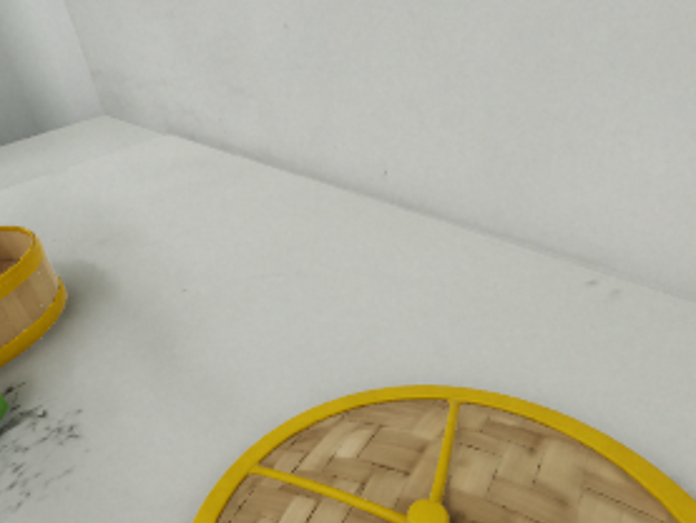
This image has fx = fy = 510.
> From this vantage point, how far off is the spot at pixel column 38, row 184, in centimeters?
roughly 89.2cm
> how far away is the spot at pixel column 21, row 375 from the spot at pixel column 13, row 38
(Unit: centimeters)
roughly 134.4cm
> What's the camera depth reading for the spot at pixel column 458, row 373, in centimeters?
roughly 32.4cm
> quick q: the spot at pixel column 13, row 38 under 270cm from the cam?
yep
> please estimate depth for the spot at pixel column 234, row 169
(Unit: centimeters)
roughly 77.7cm
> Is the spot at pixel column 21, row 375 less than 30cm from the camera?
nope
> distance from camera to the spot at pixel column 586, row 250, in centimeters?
roughly 41.2cm
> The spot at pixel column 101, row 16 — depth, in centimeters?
roughly 115.3cm
